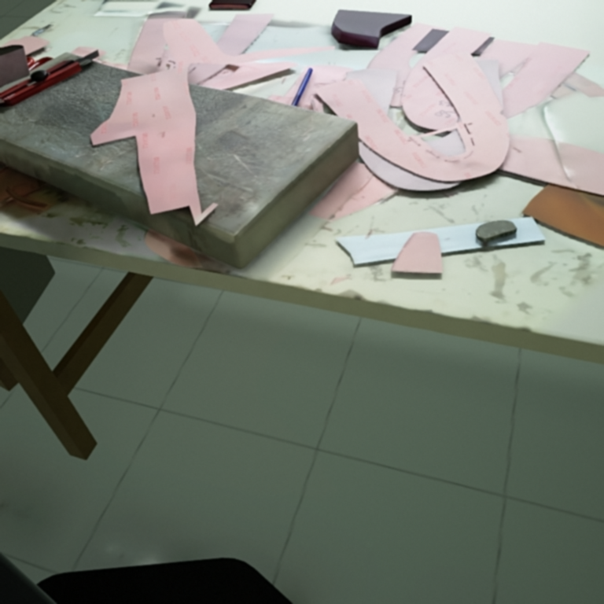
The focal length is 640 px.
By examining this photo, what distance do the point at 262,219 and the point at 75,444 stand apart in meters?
0.916

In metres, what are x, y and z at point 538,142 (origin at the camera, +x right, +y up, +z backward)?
(0.268, 0.181, -0.730)

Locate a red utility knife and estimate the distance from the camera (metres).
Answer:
[27, 87], 0.836 metres

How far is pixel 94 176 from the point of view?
27.51 inches

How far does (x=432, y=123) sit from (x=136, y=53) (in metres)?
0.508

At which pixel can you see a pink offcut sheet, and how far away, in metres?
[155,103], 0.786 metres

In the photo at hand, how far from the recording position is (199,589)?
2.987 feet

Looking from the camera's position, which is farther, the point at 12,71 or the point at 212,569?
the point at 212,569

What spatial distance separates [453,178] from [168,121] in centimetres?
33.4

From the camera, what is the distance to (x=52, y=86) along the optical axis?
0.855 meters

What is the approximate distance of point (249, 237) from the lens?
62.0 cm

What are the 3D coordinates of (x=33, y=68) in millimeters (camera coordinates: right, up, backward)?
(-411, 358, -983)

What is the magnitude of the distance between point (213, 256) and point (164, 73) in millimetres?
331

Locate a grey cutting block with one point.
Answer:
(244, 163)

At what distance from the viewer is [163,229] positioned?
2.211 ft

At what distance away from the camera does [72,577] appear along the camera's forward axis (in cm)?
94.2

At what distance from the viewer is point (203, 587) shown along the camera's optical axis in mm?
912

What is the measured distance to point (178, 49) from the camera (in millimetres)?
887

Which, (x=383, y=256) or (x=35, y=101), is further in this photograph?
(x=35, y=101)

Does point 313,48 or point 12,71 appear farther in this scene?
point 313,48
